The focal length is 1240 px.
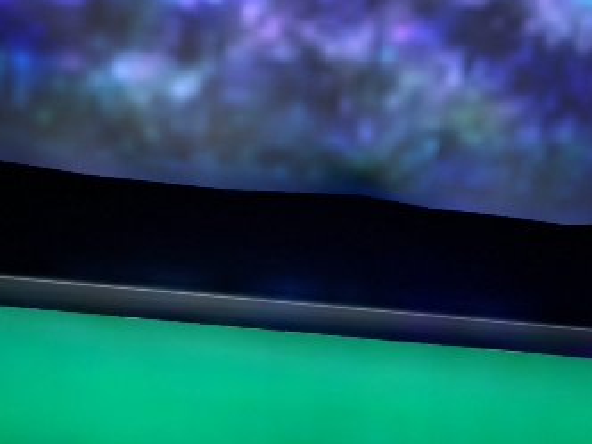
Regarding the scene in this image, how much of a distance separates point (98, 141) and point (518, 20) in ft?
0.103

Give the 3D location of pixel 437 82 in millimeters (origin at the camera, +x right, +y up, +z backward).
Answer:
(10, 10, -90)

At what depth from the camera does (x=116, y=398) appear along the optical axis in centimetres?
11.3

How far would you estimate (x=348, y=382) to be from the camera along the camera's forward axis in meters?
0.113

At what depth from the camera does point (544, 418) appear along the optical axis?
11.5cm

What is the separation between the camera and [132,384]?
0.369 ft

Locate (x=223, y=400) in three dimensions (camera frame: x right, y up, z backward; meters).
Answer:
(-0.007, -0.016, -0.113)

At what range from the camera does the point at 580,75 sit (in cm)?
8.9

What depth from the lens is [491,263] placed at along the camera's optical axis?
0.092m

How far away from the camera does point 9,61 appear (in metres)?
0.088

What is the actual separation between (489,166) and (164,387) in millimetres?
38

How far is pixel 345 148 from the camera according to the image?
9.1 cm

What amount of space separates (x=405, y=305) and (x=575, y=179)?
0.057 ft

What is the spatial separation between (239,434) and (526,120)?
0.042 meters

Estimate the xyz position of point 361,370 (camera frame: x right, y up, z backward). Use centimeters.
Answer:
(0.6, -1.3, -11.2)

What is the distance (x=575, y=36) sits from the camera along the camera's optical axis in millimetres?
88

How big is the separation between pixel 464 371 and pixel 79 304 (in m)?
0.041
